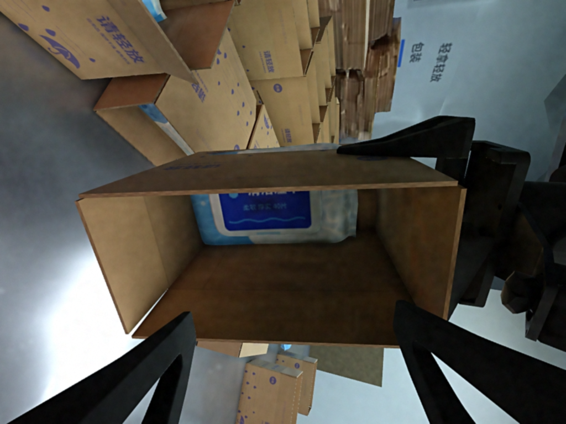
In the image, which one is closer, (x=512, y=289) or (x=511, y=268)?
(x=512, y=289)

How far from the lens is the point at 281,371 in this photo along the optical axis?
71.2 cm

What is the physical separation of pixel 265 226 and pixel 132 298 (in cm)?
11.6

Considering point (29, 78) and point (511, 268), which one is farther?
point (29, 78)

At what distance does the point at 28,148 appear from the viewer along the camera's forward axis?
227mm

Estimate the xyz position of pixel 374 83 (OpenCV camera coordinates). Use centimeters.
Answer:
(31.9, -45.1, 92.4)

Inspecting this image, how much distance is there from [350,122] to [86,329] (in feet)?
3.461

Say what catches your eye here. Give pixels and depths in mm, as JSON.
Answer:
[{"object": "brown cardboard box", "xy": [304, 301], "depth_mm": 174}]

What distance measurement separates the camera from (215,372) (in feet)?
1.892

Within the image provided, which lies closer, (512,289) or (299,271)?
(512,289)

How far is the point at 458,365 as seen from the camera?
0.070m

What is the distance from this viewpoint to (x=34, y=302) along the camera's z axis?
0.242m

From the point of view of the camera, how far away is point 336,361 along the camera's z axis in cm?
176.9

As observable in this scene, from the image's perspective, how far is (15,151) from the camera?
220mm

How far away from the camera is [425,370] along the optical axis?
0.287 feet

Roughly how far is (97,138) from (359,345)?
316 mm

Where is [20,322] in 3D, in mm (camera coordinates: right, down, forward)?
(-231, 98, 233)

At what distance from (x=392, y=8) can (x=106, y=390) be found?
120.9 cm
